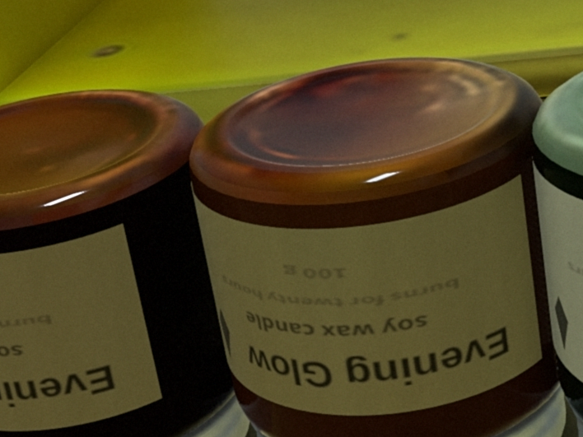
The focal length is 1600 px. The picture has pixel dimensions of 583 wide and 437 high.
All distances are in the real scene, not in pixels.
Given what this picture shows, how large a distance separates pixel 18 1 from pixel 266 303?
26.2cm

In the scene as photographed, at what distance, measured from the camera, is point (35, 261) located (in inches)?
10.52

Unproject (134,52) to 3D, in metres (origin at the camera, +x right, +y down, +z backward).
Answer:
(-0.048, -0.051, -0.492)

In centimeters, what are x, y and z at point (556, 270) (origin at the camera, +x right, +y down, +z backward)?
(4.3, 0.8, -25.7)

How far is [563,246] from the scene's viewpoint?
0.251m

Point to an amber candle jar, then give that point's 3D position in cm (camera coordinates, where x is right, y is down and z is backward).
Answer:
(418, 183), at (2.0, -0.6, -24.8)

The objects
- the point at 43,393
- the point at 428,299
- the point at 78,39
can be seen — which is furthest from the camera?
the point at 78,39

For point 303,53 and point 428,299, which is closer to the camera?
point 428,299

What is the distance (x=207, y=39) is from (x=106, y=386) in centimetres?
22.7

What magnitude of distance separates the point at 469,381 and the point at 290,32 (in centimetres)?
23.3

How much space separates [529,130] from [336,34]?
0.699 feet

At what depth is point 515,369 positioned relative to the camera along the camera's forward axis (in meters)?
0.267

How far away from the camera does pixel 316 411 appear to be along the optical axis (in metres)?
0.267

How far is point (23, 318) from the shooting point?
271mm

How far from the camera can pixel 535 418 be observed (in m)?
0.276

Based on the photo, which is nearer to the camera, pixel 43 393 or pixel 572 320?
pixel 572 320

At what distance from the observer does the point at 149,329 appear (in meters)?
0.279

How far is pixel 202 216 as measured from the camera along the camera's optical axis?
271 millimetres
